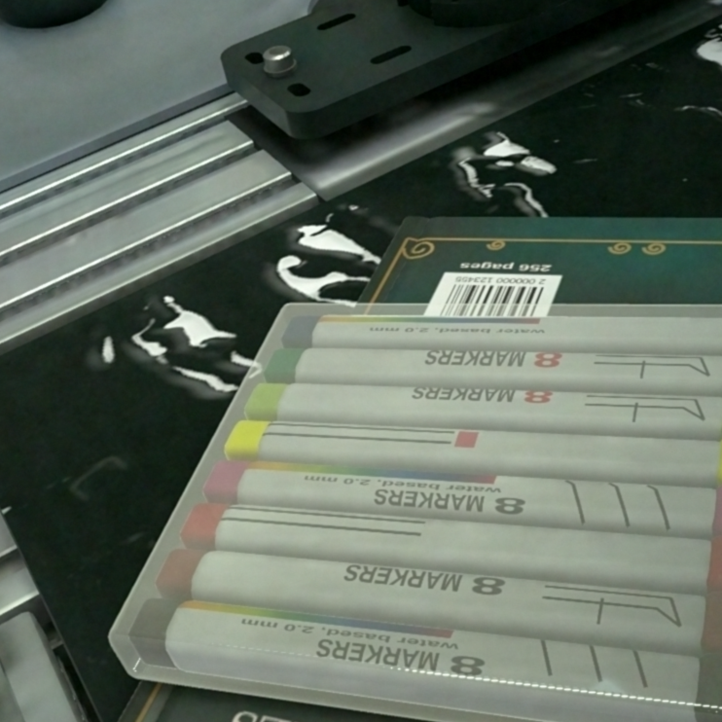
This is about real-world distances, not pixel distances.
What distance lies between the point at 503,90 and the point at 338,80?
61mm

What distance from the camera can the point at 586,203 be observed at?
33.5 cm

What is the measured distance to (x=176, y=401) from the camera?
0.302 meters

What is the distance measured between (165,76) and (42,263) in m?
0.119

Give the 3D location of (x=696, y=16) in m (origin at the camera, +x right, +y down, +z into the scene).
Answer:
(0.123, -0.127, 0.418)

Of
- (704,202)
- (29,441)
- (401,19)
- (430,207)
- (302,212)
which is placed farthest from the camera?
(401,19)

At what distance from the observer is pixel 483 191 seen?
1.150ft

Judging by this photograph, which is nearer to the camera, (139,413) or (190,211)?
(139,413)

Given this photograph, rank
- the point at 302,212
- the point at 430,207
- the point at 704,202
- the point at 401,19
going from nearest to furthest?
the point at 704,202 < the point at 430,207 < the point at 302,212 < the point at 401,19

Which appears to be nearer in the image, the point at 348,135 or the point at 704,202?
the point at 704,202

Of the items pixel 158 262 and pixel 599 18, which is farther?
pixel 599 18

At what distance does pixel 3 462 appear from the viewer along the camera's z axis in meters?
0.296

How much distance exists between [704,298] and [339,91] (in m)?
0.161

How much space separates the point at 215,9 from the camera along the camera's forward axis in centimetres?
49.8

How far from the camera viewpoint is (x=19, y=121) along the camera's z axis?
450 millimetres

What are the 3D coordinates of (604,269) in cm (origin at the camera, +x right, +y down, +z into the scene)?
(6.0, -2.3, 28.2)

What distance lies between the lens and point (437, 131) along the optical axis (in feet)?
1.279

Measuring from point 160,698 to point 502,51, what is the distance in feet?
0.865

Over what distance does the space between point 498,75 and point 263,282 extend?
0.136 meters

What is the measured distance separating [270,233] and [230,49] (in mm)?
101

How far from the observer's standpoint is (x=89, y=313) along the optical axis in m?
0.340

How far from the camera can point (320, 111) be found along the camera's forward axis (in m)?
0.372

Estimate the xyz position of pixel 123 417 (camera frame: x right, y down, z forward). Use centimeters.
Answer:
(-6.3, 1.5, 30.1)
